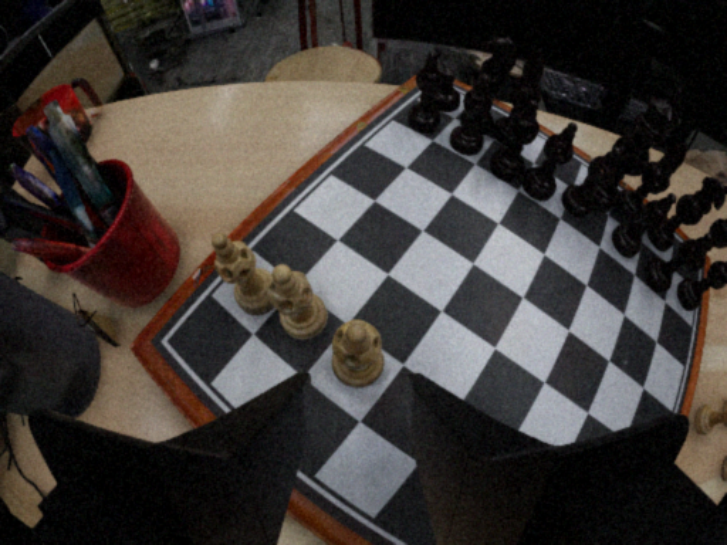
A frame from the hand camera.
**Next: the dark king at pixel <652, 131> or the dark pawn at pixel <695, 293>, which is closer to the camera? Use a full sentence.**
Depth-wise, of the dark king at pixel <652, 131> and the dark pawn at pixel <695, 293>, the nearer is the dark king.

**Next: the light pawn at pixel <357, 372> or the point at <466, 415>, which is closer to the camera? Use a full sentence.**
Depth-wise, of the light pawn at pixel <357, 372> and the point at <466, 415>, the nearer is the point at <466, 415>.

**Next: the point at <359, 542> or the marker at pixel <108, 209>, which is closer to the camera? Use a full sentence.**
Depth-wise, of the point at <359, 542> and the marker at pixel <108, 209>, the nearer is the point at <359, 542>.

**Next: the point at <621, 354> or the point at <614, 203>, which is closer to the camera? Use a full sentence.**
Depth-wise, of the point at <621, 354> and the point at <614, 203>, the nearer is the point at <621, 354>.

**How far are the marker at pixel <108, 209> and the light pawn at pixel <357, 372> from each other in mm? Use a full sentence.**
The Euclidean distance from the marker at pixel <108, 209> to the light pawn at pixel <357, 372> measures 198mm.

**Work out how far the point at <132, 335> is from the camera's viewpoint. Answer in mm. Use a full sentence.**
The range from the camera to the point at <132, 335> is 206mm.

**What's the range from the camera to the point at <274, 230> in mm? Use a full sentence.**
From the lens, the point at <274, 230> is about 216mm away.

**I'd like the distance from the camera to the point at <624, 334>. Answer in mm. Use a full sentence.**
The camera is separated from the point at <624, 334> by 183mm.

